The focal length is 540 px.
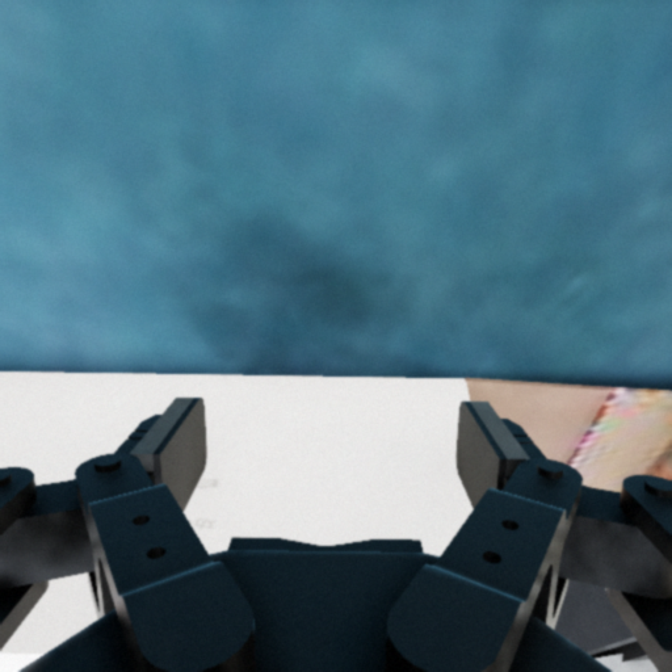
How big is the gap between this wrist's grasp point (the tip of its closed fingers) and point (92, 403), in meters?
0.08

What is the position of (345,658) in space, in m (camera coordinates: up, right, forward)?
(-0.038, 0.001, 0.064)

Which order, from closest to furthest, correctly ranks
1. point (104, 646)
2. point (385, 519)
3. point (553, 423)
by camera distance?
point (104, 646), point (385, 519), point (553, 423)

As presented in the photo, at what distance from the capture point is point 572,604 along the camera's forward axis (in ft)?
1.49

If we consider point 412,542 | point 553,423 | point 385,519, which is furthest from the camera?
point 553,423

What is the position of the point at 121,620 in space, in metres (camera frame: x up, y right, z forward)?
(-0.035, -0.026, 0.066)

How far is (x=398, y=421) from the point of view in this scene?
170 millimetres

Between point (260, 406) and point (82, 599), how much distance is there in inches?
2.76

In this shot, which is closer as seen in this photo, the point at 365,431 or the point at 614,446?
the point at 365,431

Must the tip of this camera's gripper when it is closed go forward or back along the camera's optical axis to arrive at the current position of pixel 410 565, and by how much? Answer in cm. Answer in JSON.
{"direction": "back", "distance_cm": 7.3}

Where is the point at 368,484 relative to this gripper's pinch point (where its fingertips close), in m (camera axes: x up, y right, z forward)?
(-0.016, 0.011, 0.001)

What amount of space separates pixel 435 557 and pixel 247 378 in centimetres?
11.0

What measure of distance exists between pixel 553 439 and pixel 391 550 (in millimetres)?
136

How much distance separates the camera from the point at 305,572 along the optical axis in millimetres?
79

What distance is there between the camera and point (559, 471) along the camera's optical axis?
0.341 feet

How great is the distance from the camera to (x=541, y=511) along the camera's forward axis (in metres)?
0.08

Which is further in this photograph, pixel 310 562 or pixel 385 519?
pixel 385 519

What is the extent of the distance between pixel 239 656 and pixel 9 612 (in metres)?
0.07

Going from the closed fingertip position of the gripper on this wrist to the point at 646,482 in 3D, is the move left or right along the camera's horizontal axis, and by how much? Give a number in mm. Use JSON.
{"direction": "right", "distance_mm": 59}

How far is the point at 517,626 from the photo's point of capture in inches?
2.47

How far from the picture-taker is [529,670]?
2.48 inches

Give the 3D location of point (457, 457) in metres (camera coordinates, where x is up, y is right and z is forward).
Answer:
(-0.034, 0.034, 0.153)

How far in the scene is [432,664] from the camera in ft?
0.17

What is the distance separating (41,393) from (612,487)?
221 millimetres

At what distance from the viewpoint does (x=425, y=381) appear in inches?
7.12

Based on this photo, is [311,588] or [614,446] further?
[614,446]

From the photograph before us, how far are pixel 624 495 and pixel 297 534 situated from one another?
8.1 centimetres
